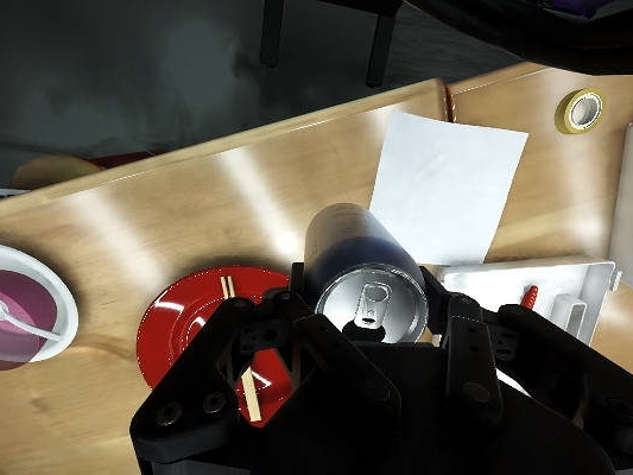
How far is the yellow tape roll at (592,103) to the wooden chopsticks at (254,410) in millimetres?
546 millimeters
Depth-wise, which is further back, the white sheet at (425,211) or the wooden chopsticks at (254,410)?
the wooden chopsticks
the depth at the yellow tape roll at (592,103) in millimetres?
285 millimeters
